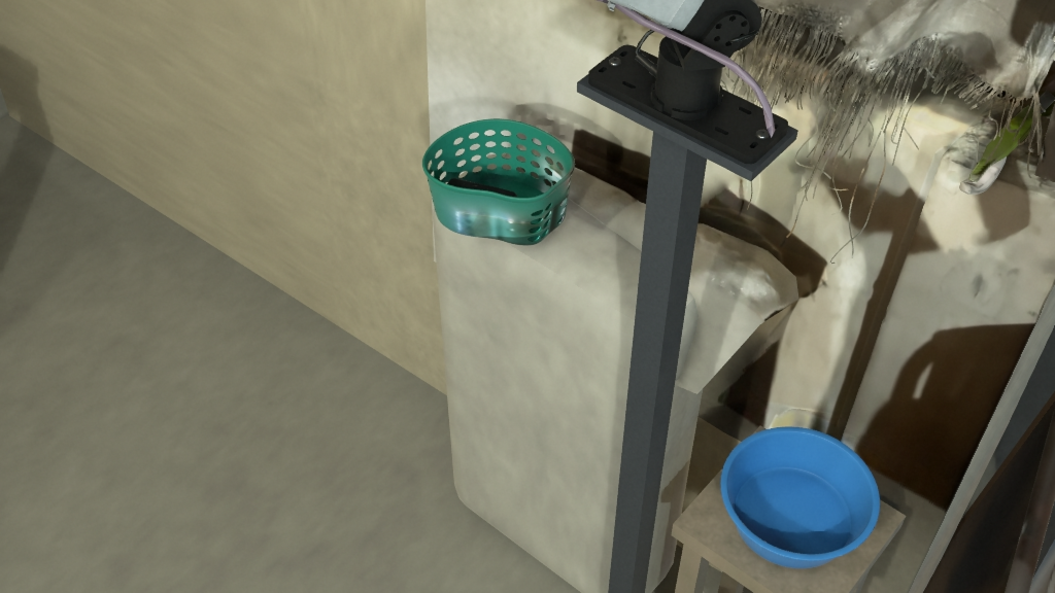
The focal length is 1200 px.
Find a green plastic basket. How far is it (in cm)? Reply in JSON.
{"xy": [474, 220], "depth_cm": 166.6}
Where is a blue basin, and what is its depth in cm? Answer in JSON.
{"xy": [786, 484], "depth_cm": 177.7}
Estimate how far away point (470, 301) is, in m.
1.849
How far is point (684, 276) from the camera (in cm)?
135.5
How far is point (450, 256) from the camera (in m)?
1.810
